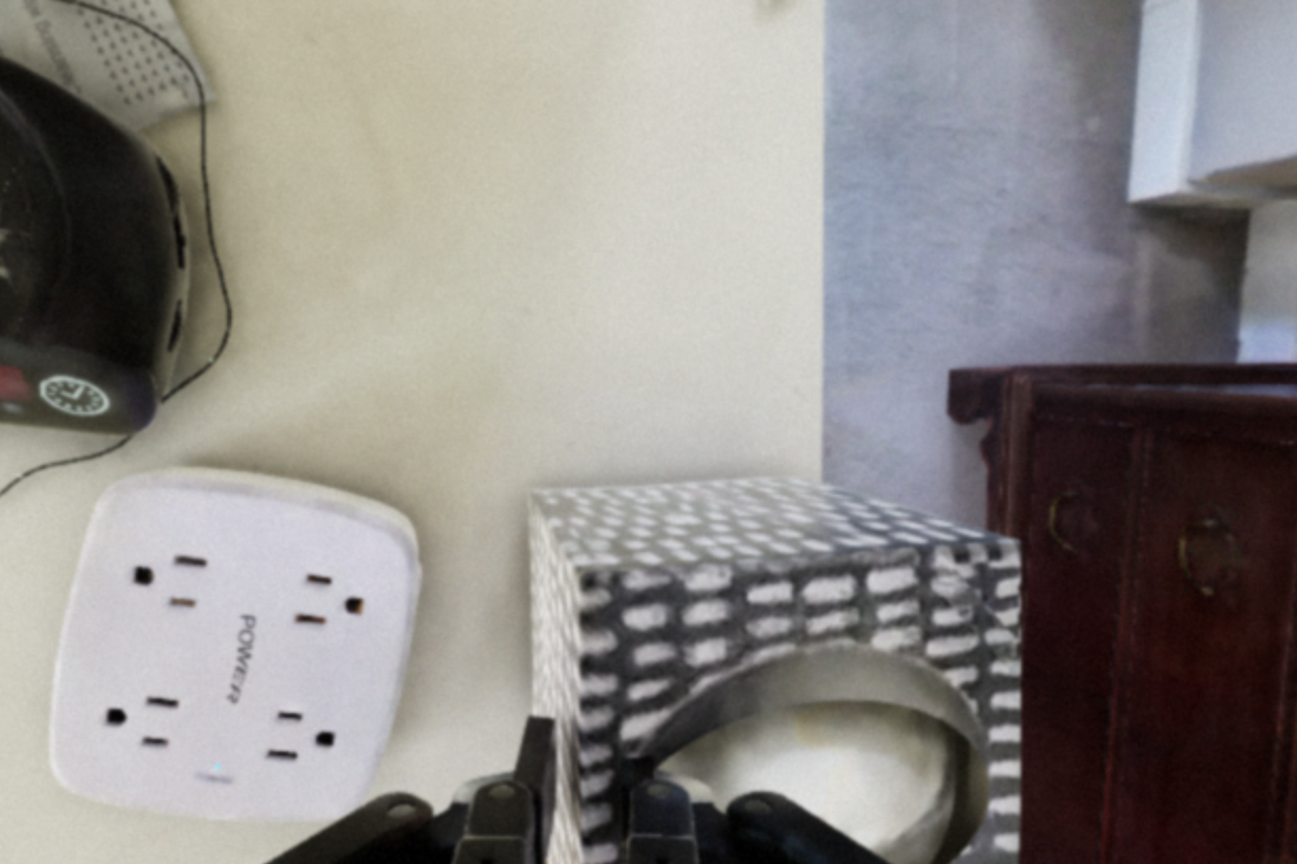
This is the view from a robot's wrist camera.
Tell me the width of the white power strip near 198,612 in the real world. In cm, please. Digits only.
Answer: 10.2
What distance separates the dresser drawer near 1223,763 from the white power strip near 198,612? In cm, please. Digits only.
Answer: 89.5
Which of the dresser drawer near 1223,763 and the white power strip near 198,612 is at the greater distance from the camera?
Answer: dresser drawer
